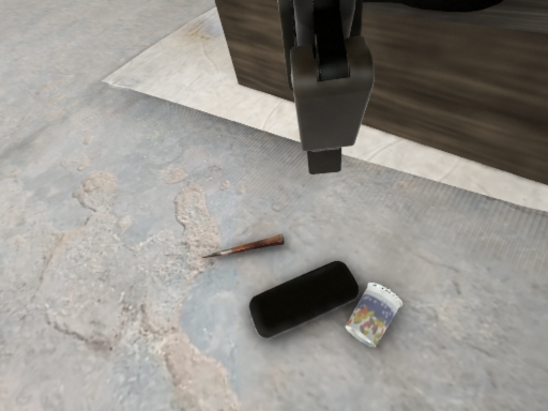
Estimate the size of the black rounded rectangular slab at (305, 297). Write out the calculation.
Real span ≈ 11.3 cm
Edges: (252, 321), (353, 276)
Span in the image = √((353 - 252)² + (321 - 276)²) = 111 px
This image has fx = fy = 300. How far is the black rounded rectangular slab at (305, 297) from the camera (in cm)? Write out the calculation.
Distance = focal length × real span / span in the image = 300 × 11.3 / 111 = 30.5 cm
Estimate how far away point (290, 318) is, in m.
0.29
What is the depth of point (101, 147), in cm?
55.1
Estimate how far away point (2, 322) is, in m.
0.36
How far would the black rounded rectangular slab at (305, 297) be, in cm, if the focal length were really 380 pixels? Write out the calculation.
Distance = focal length × real span / span in the image = 380 × 11.3 / 111 = 38.7 cm
